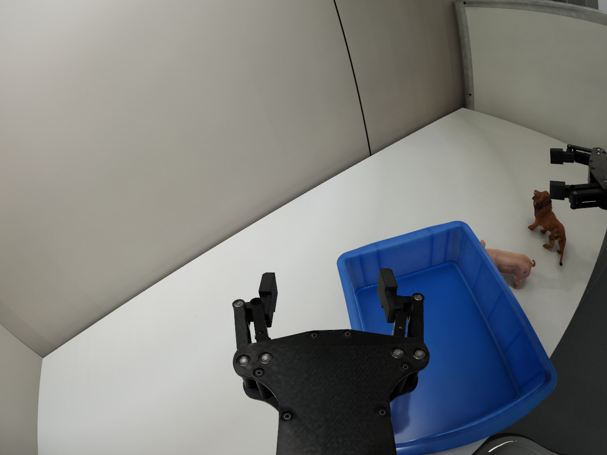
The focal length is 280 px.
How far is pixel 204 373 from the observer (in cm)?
33.9

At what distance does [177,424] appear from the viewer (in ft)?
0.928

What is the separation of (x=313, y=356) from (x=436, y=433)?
22.4 cm

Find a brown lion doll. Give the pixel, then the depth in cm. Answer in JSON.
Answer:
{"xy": [541, 215], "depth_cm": 31.4}

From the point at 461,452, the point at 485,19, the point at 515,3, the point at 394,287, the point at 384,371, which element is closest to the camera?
the point at 384,371

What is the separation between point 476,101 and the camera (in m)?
0.692

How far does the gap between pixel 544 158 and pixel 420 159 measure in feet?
1.047

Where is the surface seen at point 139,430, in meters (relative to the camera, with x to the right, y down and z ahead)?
(-0.240, 0.297, 0.279)

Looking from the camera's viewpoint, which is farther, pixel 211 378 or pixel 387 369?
pixel 211 378

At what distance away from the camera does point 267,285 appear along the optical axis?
165 millimetres

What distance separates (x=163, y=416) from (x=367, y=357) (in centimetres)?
35.8

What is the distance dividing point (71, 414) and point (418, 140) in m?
0.994

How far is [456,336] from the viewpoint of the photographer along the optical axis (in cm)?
28.2

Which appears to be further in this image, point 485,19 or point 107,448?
point 485,19

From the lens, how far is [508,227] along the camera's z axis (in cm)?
37.3

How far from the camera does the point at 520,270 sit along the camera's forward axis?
27.4cm

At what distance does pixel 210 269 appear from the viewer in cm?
50.4

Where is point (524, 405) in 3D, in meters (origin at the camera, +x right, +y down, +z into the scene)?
(0.187, 0.151, 0.147)
